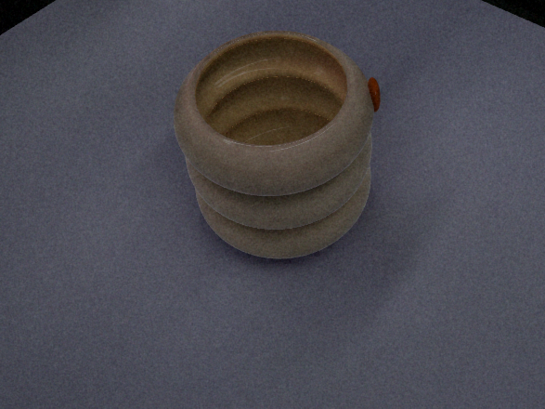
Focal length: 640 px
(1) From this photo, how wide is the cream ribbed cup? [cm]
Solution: 10.5
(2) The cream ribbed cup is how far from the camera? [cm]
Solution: 30.8
